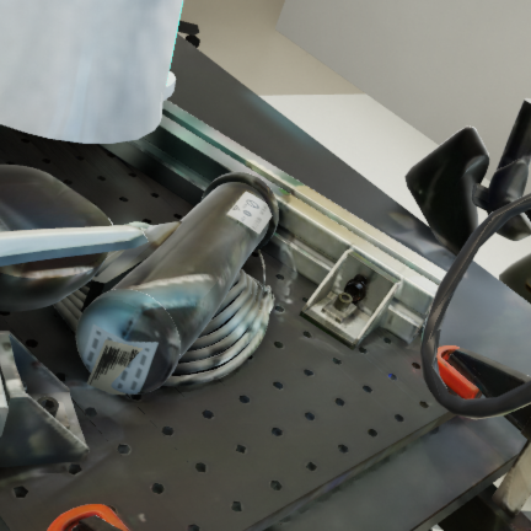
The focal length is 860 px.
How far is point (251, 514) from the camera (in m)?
0.377
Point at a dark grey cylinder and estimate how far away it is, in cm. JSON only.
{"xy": [128, 337], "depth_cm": 38.8}
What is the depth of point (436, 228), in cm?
69.9
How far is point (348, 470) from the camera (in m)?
0.426
